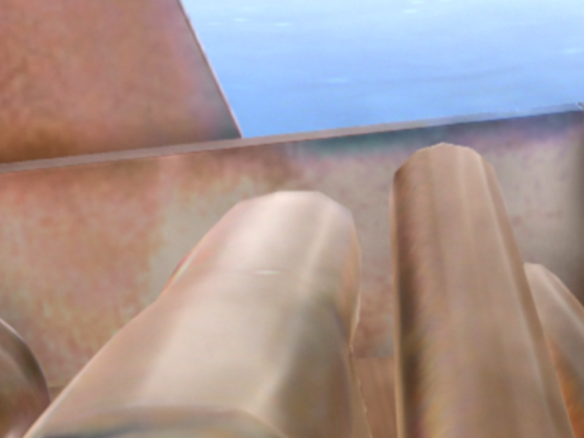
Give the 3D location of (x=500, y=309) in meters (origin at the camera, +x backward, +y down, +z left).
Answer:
(-0.241, 0.014, -0.032)

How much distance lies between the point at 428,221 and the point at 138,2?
91 millimetres

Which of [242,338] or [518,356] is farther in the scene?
[518,356]

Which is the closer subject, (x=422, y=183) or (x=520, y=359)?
(x=520, y=359)

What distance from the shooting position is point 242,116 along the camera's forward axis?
740 mm

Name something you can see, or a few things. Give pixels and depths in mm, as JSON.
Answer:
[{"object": "brown wooden handle", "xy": [505, 425], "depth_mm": 212}]

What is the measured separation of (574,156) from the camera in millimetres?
331

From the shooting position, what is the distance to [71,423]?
0.473 feet

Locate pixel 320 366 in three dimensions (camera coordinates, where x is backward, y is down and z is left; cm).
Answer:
(-17.2, 1.6, -0.3)

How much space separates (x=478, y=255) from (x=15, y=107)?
0.393 ft

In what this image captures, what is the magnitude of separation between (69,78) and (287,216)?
0.085 metres

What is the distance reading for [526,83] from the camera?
748 mm

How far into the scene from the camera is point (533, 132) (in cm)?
32.9

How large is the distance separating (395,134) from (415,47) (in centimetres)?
55.1

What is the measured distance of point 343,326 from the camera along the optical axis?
0.731 ft

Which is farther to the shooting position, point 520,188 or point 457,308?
point 520,188

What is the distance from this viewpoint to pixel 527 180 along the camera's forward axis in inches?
13.06

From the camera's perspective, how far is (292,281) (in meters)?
0.213
